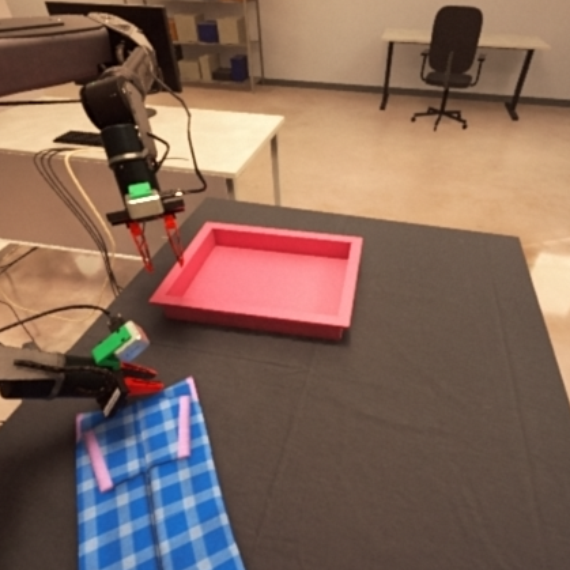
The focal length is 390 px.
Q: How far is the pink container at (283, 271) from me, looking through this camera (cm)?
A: That's 90.1 cm.
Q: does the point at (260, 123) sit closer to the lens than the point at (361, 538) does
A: No.
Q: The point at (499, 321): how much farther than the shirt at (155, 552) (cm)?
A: Roughly 27.5 cm farther from the camera.
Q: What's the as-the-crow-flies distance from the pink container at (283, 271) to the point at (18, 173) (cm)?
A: Roughly 147.6 cm.
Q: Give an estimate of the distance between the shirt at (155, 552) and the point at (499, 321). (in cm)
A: 70.2 cm
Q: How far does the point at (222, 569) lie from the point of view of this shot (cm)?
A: The point at (222, 569) sits about 44.9 cm away.
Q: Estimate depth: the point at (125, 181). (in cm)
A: Maybe 59.1 cm.
